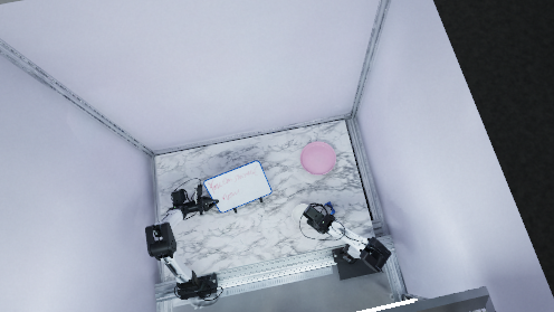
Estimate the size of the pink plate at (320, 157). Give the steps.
Actual size ≈ 19.8 cm
Opposite edges: (300, 158), (336, 158)
Apparent size = 336 − 300 = 36 px
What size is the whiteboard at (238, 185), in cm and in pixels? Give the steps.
Actual size ≈ 29.8 cm
Opposite edges: (211, 197), (265, 175)
Apparent size = √((265 − 211)² + (197 − 175)²) = 58 px
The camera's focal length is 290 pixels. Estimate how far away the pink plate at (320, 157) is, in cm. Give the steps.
Distance = focal length × actual size / apparent size = 290 × 19.8 / 36 = 159.5 cm
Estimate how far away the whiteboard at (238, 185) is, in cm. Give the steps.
Distance = focal length × actual size / apparent size = 290 × 29.8 / 58 = 149.0 cm
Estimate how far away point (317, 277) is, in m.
1.478
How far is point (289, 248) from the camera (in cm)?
151.6
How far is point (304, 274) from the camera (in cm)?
148.4
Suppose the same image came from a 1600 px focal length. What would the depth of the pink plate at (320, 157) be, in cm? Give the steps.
Distance = focal length × actual size / apparent size = 1600 × 19.8 / 36 = 880.0 cm
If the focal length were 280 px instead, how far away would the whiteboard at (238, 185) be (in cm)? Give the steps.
Distance = focal length × actual size / apparent size = 280 × 29.8 / 58 = 143.9 cm
